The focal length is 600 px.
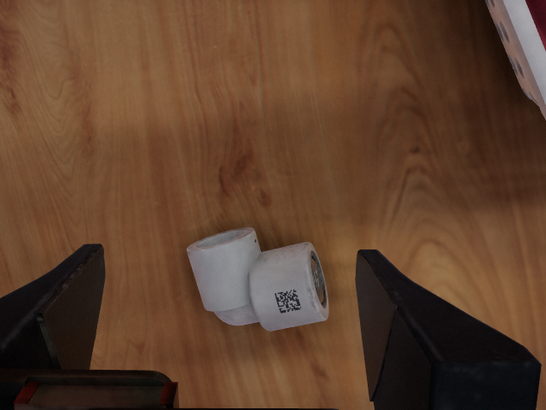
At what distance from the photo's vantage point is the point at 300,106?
0.921 feet

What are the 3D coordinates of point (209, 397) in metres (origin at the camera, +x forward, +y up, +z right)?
(0.328, -0.106, -0.035)

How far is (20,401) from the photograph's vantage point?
112 mm

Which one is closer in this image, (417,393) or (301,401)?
(417,393)

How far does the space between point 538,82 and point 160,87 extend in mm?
172

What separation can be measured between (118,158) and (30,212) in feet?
0.200

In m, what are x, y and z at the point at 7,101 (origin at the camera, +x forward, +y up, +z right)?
(0.303, 0.053, -0.137)

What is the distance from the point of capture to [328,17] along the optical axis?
0.269m

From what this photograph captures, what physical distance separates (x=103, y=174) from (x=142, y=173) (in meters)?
0.021

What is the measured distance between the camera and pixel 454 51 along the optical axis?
0.867 feet

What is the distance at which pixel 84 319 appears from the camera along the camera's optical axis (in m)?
0.177

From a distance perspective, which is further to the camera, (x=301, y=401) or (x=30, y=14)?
(x=301, y=401)

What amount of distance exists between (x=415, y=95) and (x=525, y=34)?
92 millimetres

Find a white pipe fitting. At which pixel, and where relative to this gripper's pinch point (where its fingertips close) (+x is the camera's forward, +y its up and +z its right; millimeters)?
[233,282], offset (67, -7, -4)

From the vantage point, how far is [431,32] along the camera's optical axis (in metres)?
0.264

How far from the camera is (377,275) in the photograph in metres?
0.178

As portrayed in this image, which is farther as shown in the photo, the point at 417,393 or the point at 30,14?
the point at 30,14

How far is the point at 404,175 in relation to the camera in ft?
0.923
